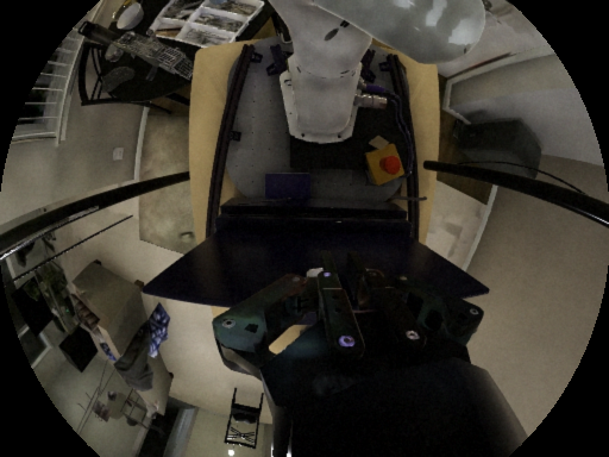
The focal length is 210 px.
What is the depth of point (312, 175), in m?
0.498
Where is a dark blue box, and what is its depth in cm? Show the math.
Position in the image: (293, 189)
Endpoints: (265, 186), (310, 186)
Size in pixels = 310 − 265 = 45 px
Real size ≈ 10.2 cm
Distance = focal length × real size / size in pixels = 210 × 10.2 / 45 = 47.6 cm
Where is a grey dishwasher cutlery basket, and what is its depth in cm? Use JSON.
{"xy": [156, 60], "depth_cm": 44.9}
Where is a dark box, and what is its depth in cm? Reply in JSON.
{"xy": [352, 208], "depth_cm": 44.3}
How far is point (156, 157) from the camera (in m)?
1.373
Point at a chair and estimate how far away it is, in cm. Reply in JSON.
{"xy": [107, 100], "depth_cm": 61.6}
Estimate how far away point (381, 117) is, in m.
0.419
